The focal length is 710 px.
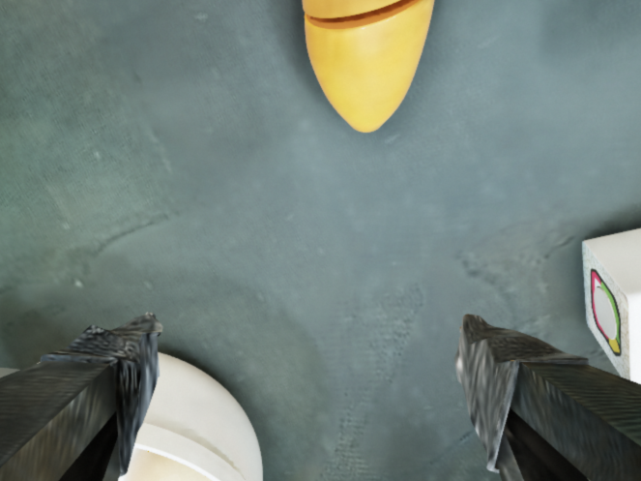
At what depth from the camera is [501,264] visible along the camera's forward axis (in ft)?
0.819

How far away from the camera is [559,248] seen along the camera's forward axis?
0.812 feet

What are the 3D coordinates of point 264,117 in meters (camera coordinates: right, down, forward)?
(-0.017, -0.038, 0.219)

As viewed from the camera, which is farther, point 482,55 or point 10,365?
point 10,365

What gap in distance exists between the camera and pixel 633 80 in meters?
0.220

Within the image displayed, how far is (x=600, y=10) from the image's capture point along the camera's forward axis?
20.9 centimetres

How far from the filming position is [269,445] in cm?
28.6

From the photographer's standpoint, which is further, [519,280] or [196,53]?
[519,280]

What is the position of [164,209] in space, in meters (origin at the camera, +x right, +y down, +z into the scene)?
(-0.051, -0.010, 0.233)

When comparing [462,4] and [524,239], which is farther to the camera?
[524,239]

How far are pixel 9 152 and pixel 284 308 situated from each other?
0.105 m

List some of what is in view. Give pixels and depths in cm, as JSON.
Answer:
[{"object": "white segmented block", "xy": [634, 313], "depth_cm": 21.6}]

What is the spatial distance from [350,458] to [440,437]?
0.037m

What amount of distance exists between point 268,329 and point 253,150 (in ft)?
0.228

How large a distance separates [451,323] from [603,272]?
2.21 inches

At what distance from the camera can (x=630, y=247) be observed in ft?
0.771

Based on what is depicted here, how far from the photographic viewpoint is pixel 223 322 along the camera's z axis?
0.256 m

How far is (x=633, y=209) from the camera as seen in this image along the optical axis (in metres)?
0.242
